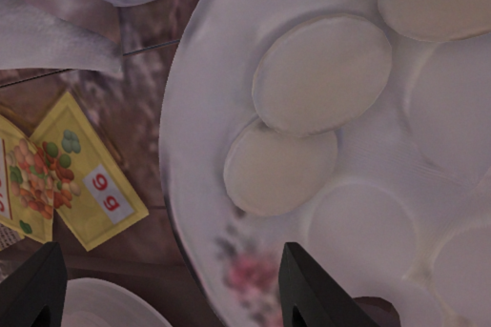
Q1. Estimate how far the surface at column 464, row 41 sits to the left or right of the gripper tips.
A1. 9.2cm to the right

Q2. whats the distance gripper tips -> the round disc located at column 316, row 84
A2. 7.8cm

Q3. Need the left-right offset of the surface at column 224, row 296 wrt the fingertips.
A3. 2.1cm to the right

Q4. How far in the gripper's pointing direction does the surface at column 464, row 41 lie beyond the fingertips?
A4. 5.9cm

